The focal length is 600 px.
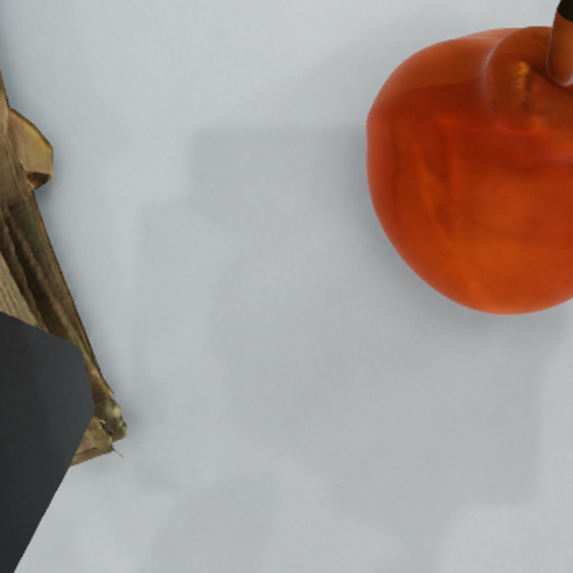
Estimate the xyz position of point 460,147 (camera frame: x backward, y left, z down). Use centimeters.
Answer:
(-12.7, -3.9, -3.1)

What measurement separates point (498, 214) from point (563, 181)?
0.017 meters

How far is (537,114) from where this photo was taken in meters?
0.105

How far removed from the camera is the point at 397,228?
15.1 centimetres

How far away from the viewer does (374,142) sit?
15.3 cm

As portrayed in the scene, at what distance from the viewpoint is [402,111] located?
13.4cm

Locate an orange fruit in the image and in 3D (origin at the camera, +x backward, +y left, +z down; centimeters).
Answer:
(507,216), at (-12.6, -4.9, -1.5)

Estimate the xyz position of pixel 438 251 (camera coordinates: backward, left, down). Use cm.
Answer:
(-14.2, -3.7, -0.9)

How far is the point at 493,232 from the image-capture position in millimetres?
129

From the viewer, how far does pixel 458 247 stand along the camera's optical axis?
0.137 m

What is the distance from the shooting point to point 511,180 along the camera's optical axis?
123 mm

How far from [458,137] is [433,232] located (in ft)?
0.082

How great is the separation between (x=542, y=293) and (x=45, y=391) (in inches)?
4.68

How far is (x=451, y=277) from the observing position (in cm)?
14.6
